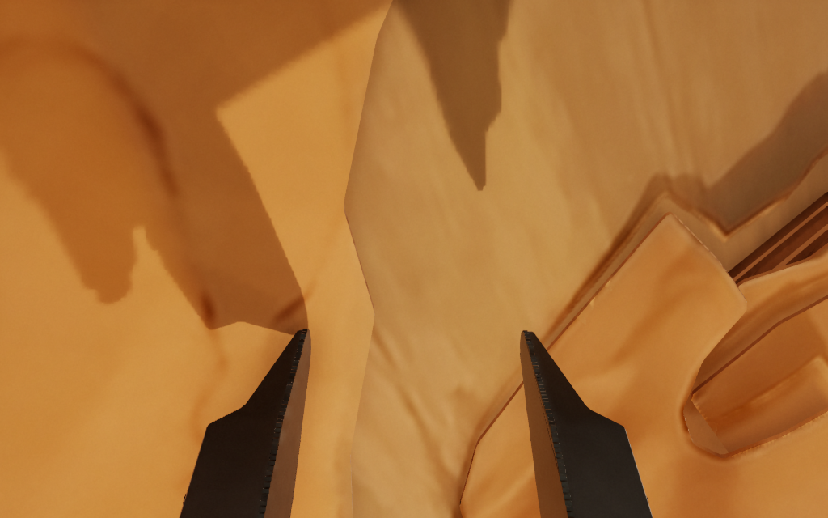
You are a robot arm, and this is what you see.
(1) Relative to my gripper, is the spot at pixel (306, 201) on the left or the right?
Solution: left
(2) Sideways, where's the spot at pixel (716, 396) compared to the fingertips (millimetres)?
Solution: right 90 mm
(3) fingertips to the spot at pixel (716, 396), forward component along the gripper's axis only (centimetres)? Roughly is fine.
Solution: around 3 cm
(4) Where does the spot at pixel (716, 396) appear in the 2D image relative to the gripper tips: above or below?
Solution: below
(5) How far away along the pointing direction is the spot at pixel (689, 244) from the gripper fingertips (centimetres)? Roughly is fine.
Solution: around 5 cm
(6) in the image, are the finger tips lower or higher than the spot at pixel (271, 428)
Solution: higher
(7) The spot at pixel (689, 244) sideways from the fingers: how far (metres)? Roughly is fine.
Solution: right 0.08 m
